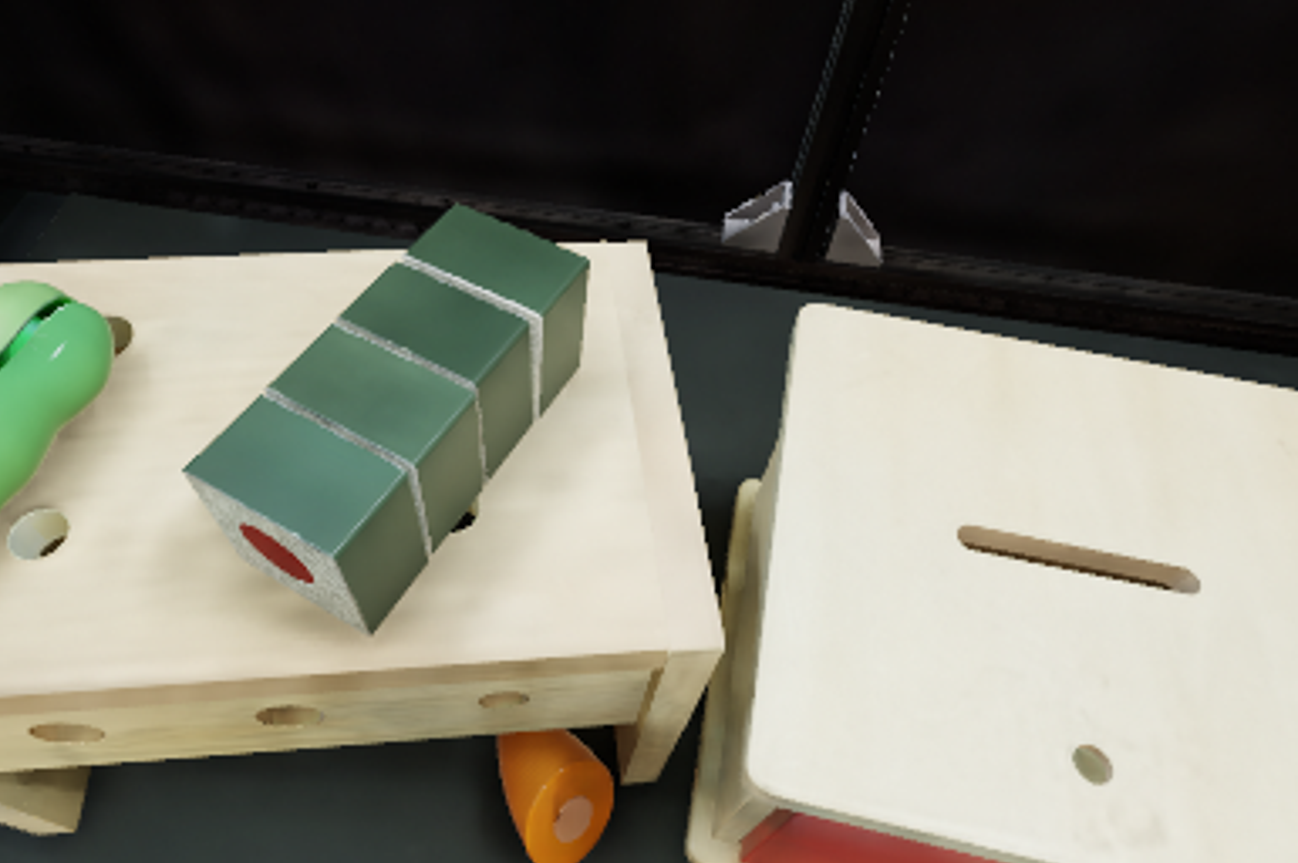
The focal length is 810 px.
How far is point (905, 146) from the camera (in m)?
0.365
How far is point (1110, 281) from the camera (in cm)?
39.3
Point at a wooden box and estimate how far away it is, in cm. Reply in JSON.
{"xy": [1168, 766], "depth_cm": 17.8}
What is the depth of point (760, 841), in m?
0.230
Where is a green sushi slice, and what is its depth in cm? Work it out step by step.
Position in the image: (409, 305)
Edge pixels: (384, 270), (529, 428)
Span in the image = √((529 - 384)² + (428 - 270)²) = 214 px
True span ≈ 4.8 cm
Depth = focal length × true span / span in the image = 810 × 4.8 / 214 = 18.2 cm
